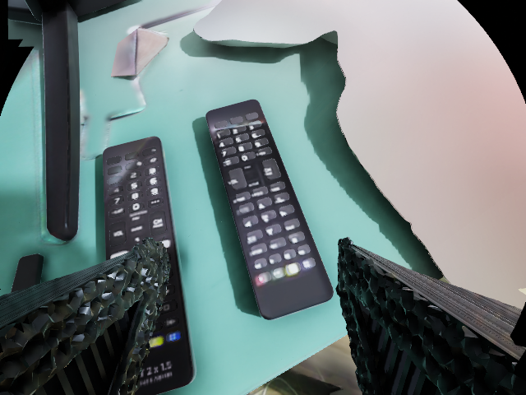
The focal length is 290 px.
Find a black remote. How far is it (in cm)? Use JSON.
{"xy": [259, 216], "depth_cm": 19.6}
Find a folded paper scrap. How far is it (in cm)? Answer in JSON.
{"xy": [141, 41], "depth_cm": 30.4}
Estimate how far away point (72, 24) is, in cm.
29.7
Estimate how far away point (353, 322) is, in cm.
8.9
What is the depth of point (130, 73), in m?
0.278
